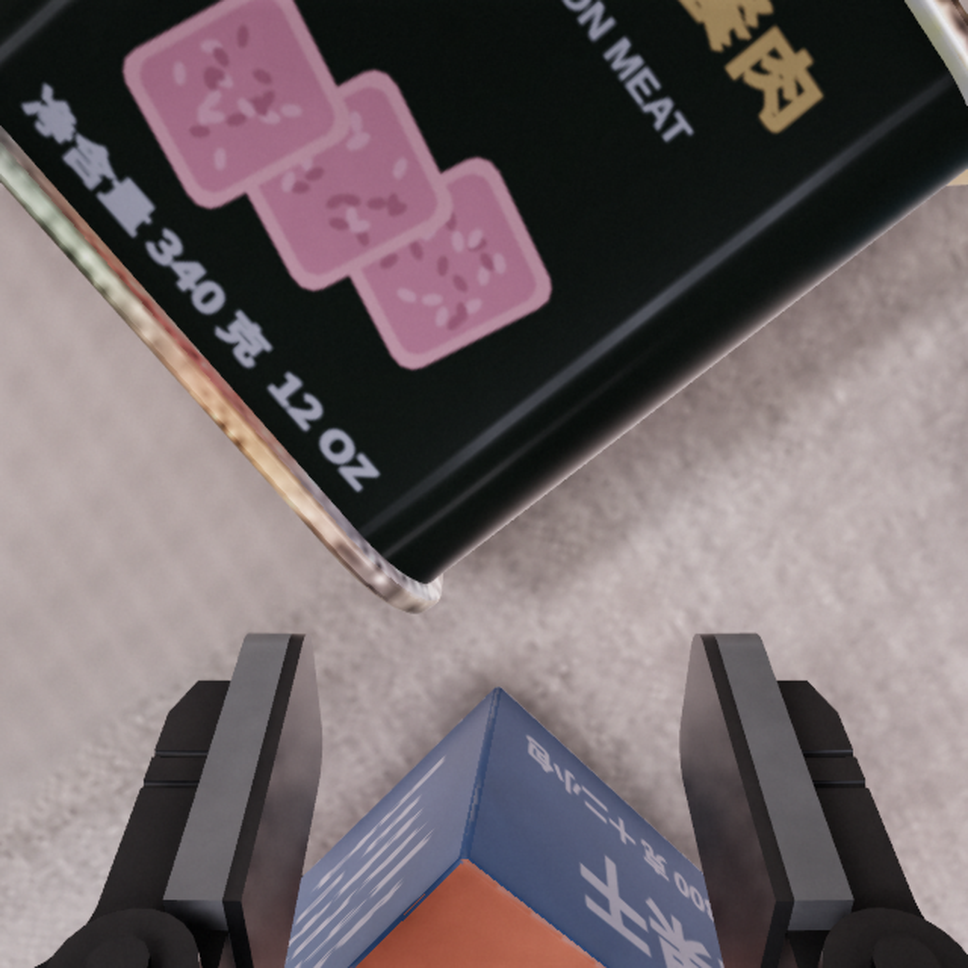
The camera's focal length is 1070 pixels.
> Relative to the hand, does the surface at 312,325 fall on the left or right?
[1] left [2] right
[1]
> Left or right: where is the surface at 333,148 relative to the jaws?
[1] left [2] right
[1]
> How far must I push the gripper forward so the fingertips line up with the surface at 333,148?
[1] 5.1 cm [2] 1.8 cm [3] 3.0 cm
[3]
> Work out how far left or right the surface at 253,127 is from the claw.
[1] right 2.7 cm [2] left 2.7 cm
[2]
